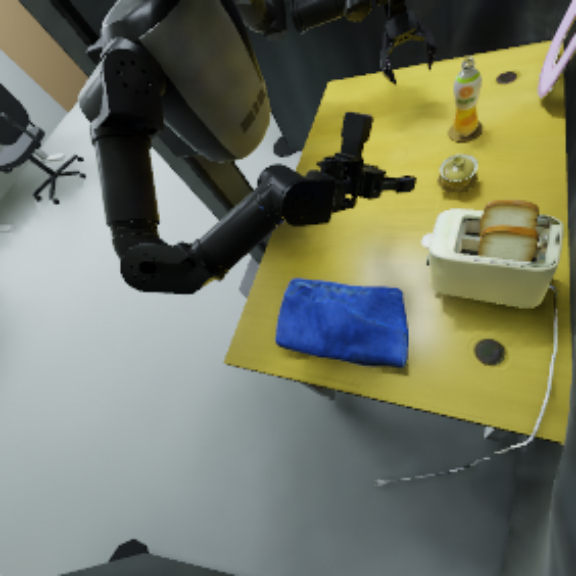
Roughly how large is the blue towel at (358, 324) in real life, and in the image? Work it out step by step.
Actual span ≈ 32.9 cm
Edge pixels: (278, 316), (408, 329)
Span in the image = sqrt((408 - 278)^2 + (329 - 316)^2) = 131 px
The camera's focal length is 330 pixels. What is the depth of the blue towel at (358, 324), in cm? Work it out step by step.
Distance = focal length * actual span / span in the image = 330 * 32.9 / 131 = 82.9 cm
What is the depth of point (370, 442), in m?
1.379
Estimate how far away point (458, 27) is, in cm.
134.0
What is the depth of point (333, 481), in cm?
136.1
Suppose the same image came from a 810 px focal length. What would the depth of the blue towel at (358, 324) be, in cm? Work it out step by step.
Distance = focal length * actual span / span in the image = 810 * 32.9 / 131 = 203.4 cm
